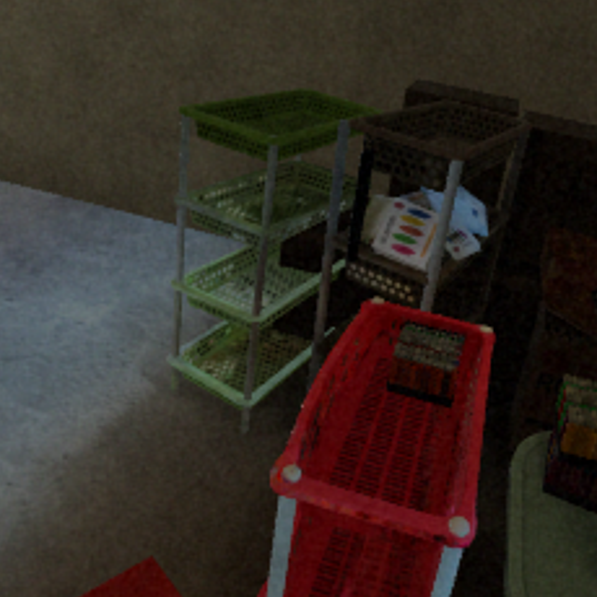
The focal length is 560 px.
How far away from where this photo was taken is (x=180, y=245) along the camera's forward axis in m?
1.629

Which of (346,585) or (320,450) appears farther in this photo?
(346,585)

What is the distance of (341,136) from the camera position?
118.5 centimetres

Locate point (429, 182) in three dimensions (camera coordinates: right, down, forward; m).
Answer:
(0.274, -0.245, 1.110)

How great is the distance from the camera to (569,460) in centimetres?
91.9

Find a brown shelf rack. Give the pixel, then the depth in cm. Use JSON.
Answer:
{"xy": [411, 144], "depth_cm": 106.3}

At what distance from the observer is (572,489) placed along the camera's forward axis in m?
0.954

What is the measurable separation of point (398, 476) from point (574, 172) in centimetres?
100.7

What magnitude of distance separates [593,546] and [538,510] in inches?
3.65

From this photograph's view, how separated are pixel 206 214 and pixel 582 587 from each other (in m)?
1.112

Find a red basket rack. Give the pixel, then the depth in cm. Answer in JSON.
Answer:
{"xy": [390, 551], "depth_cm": 113.5}

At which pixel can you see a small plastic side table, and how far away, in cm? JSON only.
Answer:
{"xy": [585, 574], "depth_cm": 87.0}

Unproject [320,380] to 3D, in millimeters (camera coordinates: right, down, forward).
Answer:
(49, 119, 996)

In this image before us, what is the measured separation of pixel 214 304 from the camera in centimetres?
161.5

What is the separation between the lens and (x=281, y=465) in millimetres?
854

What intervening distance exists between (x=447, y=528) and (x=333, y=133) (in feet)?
3.439

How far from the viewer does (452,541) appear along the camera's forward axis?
764mm

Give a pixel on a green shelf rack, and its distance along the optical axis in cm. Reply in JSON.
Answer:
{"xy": [253, 123], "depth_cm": 162.0}

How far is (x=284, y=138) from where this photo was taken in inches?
50.86

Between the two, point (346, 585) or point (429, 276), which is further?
point (429, 276)
